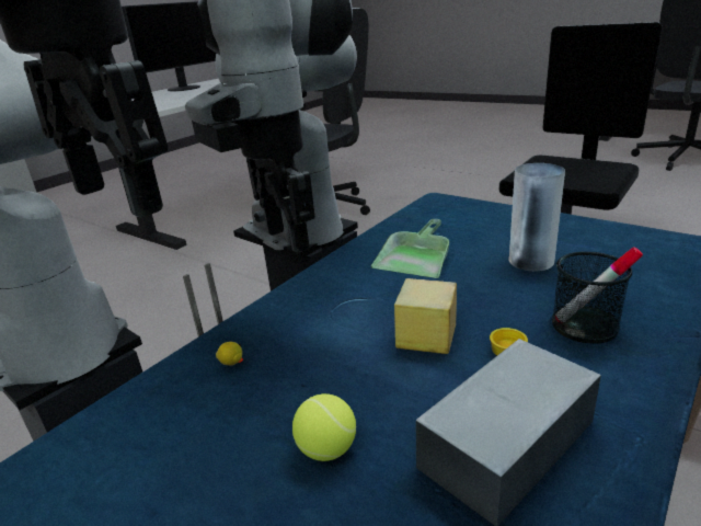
Range to the spot at pixel (107, 338)? Tell me briefly.
Answer: Somewhere near 73 cm.
Identify the one closer to the camera: the light green dustpan at (418, 251) or the grey box at (519, 387). Answer in a sentence.
Answer: The grey box is closer to the camera.
how far is it the light green dustpan at (418, 251) to the tall cylinder at (525, 239)
Answer in a sentence.
Answer: It comes to 20 cm.
The black pen cup at (573, 329): how much farther than the yellow-green tennis ball at (324, 415)? Tell me briefly.
Answer: 17 cm behind.
Please compute the straight-line distance between the yellow-green tennis ball at (324, 415) and the yellow cube at (433, 317). Tell me briefly.
Answer: Close to 22 cm.
Would you say the yellow rubber duck at (228, 354) lies more than 90 cm from where the camera is?
Answer: no
Would you say the yellow cube at (433, 317) lies more than 30 cm from where the camera is?
Answer: yes
Please tell me the depth of the tall cylinder at (525, 239) as seen from the camera. Tell me briefly.
Answer: 84 cm, roughly.
